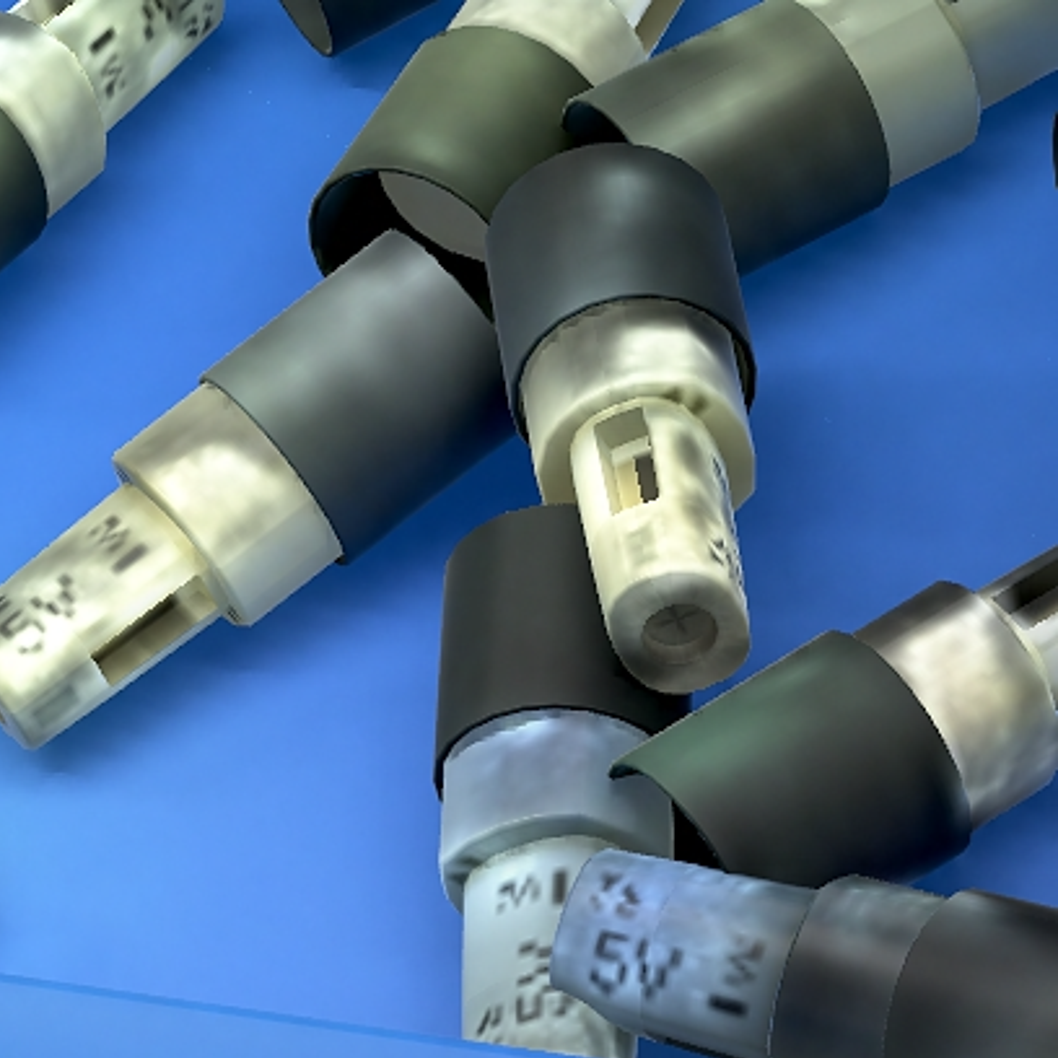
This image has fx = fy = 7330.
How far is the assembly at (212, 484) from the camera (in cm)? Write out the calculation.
Real size ≈ 2.0 cm
Opposite edges: (160, 417), (295, 590)
Size in pixels = √((295 - 160)² + (590 - 417)²) = 219 px
Distance = focal length × real size / size in pixels = 7330 × 2.0 / 219 = 66.9 cm
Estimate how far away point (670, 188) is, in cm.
65.8
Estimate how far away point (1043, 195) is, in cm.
68.3
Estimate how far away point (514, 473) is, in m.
0.677
